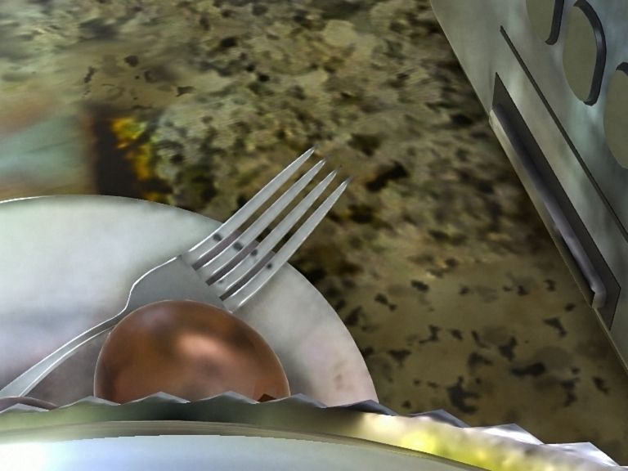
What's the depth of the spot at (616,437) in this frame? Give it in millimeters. 317 millimeters.
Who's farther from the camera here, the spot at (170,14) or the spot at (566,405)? The spot at (170,14).
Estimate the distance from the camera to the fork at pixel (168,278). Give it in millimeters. 331 millimeters.
